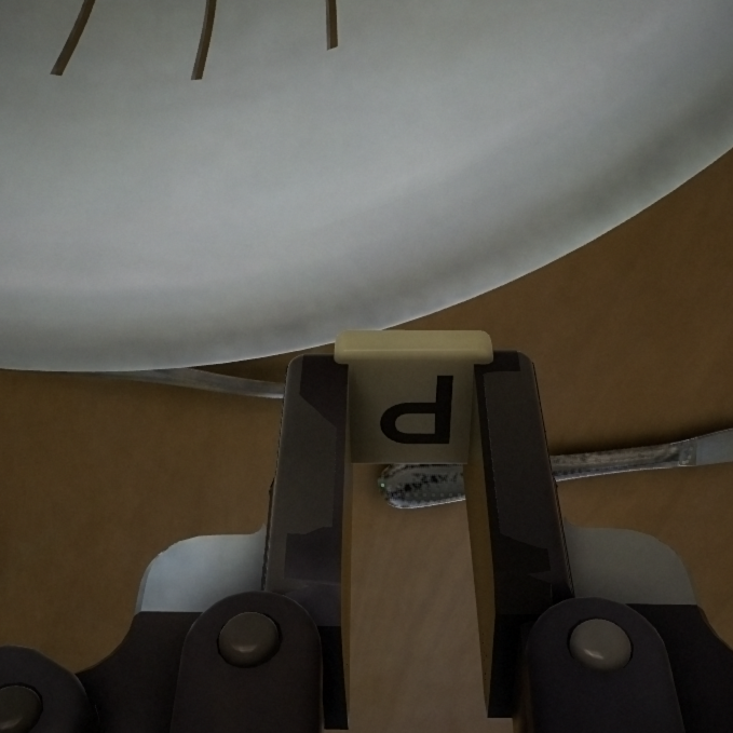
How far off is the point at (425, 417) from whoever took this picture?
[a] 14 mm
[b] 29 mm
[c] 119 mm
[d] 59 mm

[c]

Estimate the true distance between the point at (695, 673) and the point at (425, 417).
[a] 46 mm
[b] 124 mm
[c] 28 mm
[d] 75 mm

[a]

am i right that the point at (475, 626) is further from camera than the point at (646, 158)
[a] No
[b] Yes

[b]

